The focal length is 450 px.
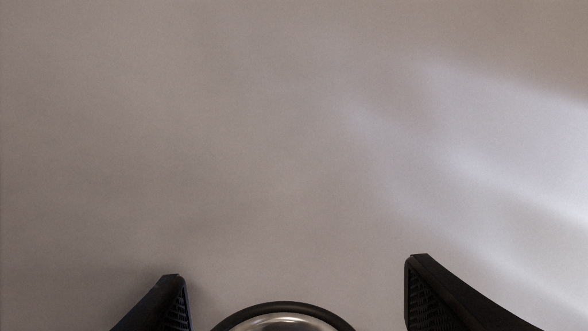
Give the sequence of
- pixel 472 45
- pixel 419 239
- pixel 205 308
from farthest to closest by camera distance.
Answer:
pixel 419 239
pixel 472 45
pixel 205 308

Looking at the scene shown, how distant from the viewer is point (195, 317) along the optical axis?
0.129 meters

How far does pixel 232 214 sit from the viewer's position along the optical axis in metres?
0.122

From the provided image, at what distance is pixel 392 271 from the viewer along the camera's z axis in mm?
176

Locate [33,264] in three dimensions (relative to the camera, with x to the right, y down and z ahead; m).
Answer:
(-0.057, 0.021, 0.097)

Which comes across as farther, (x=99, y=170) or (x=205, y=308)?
(x=205, y=308)

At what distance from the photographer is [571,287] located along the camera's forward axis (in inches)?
11.88

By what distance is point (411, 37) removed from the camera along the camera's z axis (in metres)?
0.134

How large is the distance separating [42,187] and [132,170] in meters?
0.018

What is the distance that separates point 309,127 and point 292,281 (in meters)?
0.053

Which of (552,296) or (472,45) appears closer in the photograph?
(472,45)

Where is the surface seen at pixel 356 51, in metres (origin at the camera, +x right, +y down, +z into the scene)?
(0.017, -0.032, 0.124)

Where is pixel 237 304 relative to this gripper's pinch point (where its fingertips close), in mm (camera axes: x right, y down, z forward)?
(-18, 7, 17)

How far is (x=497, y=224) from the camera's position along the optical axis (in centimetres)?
20.9

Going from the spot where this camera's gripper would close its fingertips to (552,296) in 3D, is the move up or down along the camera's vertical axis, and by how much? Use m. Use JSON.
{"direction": "down", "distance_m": 0.049}

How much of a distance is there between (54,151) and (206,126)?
3.3cm

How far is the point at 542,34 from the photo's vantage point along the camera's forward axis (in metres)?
0.171

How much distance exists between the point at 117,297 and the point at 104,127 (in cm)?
4.5

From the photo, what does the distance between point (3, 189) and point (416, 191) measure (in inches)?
5.02

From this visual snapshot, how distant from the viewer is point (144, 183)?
10.5 centimetres

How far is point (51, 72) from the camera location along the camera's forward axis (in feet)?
0.281

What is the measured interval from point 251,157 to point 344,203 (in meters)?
0.041

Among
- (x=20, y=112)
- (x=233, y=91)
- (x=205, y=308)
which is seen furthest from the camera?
(x=205, y=308)

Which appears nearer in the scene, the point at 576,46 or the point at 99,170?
the point at 99,170

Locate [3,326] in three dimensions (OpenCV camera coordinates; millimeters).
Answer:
(-64, 35, 99)

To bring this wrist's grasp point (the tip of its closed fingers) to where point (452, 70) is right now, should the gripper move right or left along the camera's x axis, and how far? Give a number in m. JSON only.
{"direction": "right", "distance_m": 0.052}

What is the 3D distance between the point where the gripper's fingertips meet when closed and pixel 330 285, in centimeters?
4.1
